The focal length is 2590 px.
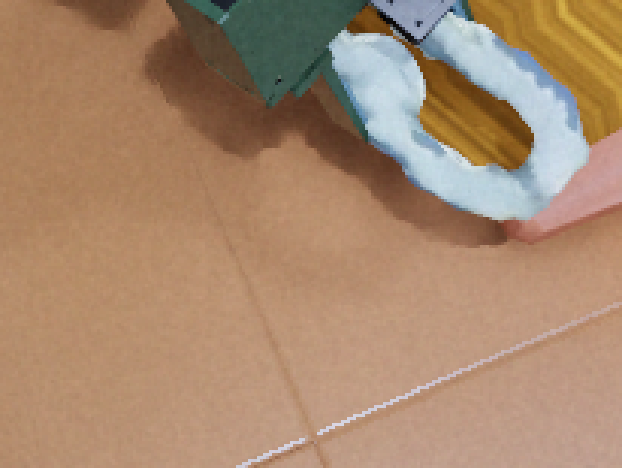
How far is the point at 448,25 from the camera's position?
1.23 m

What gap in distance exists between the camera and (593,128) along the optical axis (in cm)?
134.0

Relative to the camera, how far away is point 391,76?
122.0 cm

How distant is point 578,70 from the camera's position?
1.34 metres

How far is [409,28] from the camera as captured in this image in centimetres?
113.5

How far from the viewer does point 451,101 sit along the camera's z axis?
1342 mm
